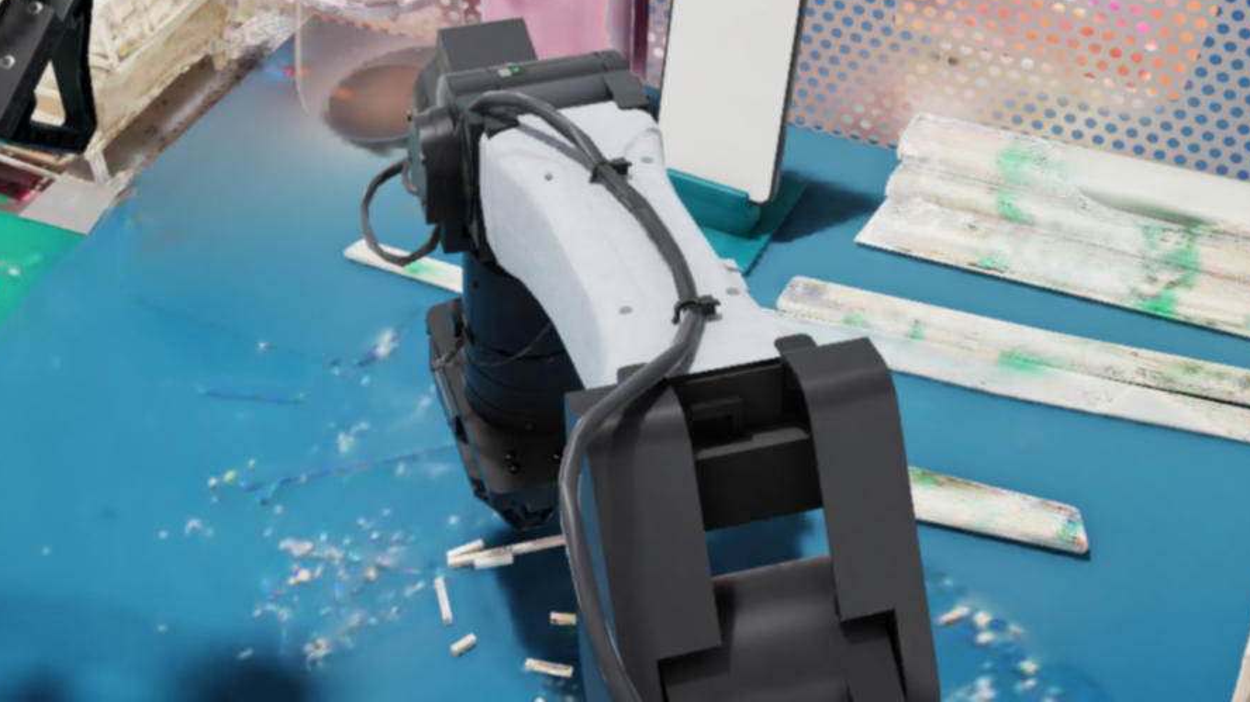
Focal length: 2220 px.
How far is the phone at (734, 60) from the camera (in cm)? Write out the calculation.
True span ≈ 7.4 cm
Edges: (664, 49), (796, 70)
Span in the image = √((796 − 664)² + (70 − 49)²) = 134 px
Distance = focal length × true span / span in the image = 2220 × 7.4 / 134 = 122.6 cm
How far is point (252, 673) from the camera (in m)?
0.983
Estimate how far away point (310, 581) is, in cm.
102.3
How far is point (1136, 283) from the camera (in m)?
1.162
